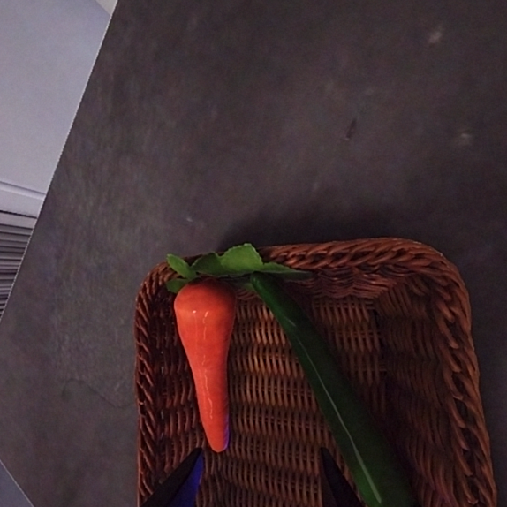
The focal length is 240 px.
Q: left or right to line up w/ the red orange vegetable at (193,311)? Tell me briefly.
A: Hmm, left.
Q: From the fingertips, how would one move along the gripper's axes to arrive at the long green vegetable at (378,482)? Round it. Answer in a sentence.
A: The fingertips need to go 0.06 meters right, 0.03 meters down and 0.01 meters forward.
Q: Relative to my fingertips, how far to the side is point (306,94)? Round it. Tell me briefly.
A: 0.03 meters right or so.
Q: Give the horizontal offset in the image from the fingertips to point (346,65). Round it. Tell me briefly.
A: Close to 0.06 meters right.
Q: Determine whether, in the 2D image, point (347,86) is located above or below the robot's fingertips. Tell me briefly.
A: In the 2D image, point (347,86) is above the robot's fingertips.
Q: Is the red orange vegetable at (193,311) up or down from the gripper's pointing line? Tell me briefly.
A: Shift up.
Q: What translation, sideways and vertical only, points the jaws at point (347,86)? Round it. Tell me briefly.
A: 0.06 meters right and 0.22 meters up, then it's aligned.
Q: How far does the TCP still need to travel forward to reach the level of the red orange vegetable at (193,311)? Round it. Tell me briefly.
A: The red orange vegetable at (193,311) is 0.04 meters ahead.
